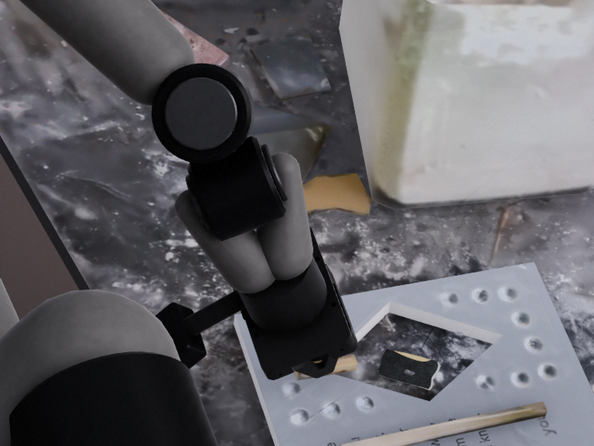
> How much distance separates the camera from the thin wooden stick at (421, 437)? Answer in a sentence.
The range from the camera to the thin wooden stick at (421, 437) is 1.62 m.
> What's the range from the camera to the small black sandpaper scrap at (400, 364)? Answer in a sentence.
The camera sees the small black sandpaper scrap at (400, 364) at a depth of 1.68 m.
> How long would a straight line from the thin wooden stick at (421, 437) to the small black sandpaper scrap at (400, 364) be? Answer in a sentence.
The distance from the thin wooden stick at (421, 437) to the small black sandpaper scrap at (400, 364) is 0.08 m.
